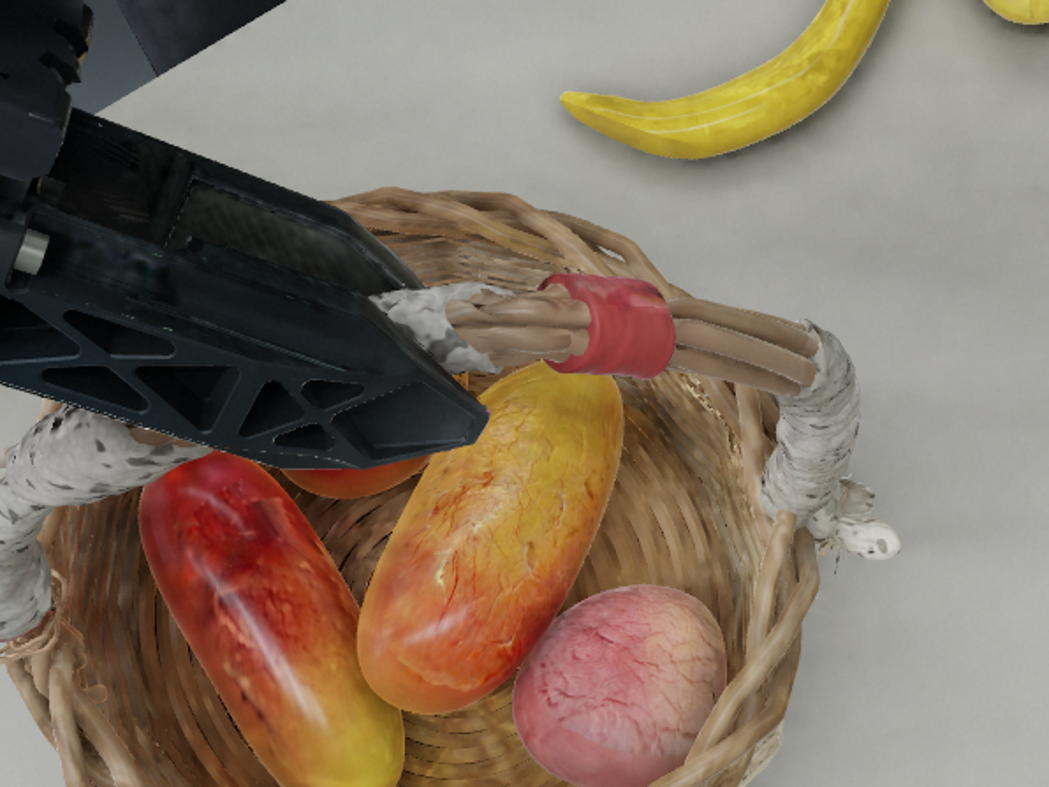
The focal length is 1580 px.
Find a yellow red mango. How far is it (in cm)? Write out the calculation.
Pixel: (506, 573)
Edge pixels: (411, 495), (575, 577)
Size in pixels = sqrt((575 - 411)^2 + (577 - 495)^2) = 183 px
Real size: about 5.1 cm
Depth = focal length * real size / size in pixels = 1580 * 5.1 / 183 = 44.0 cm
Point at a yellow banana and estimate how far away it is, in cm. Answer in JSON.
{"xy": [791, 97], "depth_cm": 55.2}
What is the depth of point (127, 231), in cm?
23.9
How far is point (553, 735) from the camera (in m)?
0.42
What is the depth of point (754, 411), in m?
0.40
